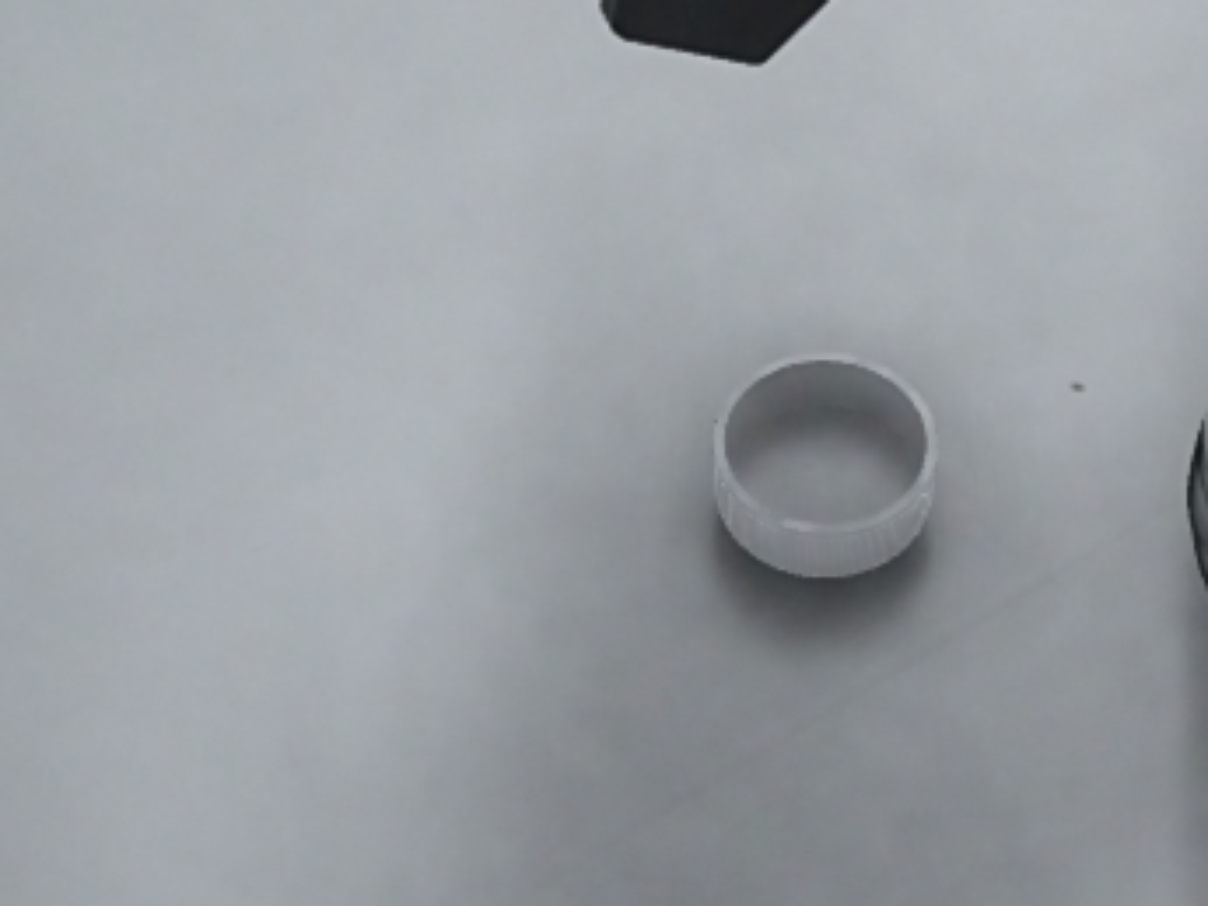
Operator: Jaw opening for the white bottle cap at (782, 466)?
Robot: 3.1cm
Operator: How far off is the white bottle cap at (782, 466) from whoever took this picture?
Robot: 56.3cm
